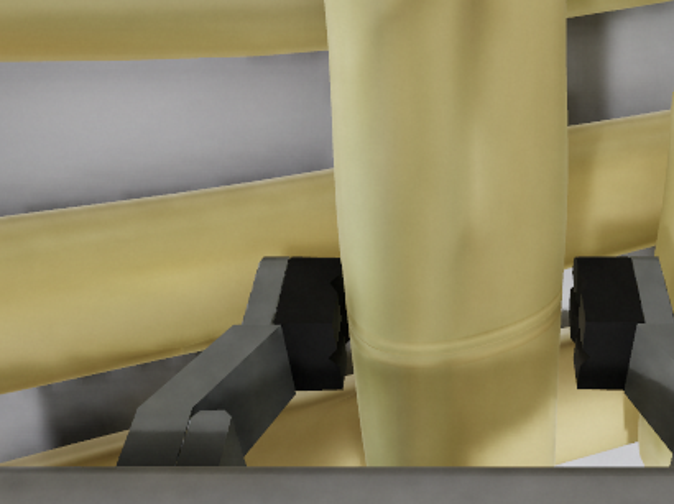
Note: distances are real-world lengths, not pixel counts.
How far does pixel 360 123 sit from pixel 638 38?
9.8cm

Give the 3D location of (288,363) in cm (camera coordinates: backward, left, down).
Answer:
(-14.2, 0.7, 1.8)

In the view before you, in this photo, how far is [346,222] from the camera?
13.3cm

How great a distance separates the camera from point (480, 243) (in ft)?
0.419

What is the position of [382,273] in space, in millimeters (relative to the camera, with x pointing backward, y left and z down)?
(-132, -8, 3)

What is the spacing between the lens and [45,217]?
0.515 feet

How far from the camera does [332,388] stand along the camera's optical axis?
147 mm

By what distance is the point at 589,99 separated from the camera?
0.188 meters

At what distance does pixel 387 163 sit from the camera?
121 mm

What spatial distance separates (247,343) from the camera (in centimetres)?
13.3

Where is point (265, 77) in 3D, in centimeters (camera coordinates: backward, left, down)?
(-16.6, 1.4, -3.5)

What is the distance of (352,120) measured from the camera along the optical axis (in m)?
0.121

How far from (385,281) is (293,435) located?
6.5 centimetres

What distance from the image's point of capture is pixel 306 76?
0.168 m
